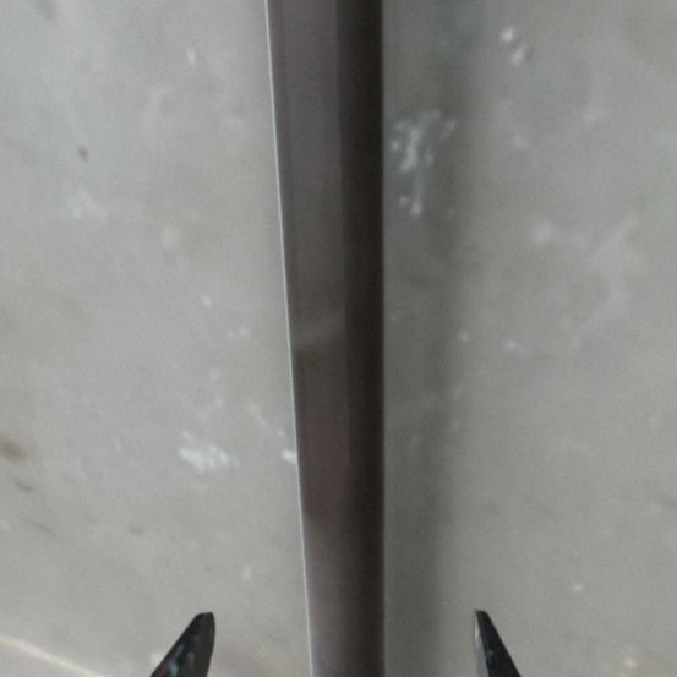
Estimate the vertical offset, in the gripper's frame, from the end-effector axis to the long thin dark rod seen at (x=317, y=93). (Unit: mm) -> up: 83 mm
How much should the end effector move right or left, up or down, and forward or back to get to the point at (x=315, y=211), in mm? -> left: 4 mm, up: 65 mm, forward: 25 mm
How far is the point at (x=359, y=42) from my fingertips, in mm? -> 95 mm
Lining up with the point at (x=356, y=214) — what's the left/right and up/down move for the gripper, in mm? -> right: 2 mm, up: 64 mm
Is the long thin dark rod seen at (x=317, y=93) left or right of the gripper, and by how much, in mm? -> left: 3 mm
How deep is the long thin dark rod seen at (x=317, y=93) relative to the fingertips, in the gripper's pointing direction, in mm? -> 26 mm
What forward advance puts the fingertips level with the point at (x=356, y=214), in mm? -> 26 mm
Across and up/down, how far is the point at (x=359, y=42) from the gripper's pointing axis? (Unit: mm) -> right: 3 mm, up: 91 mm
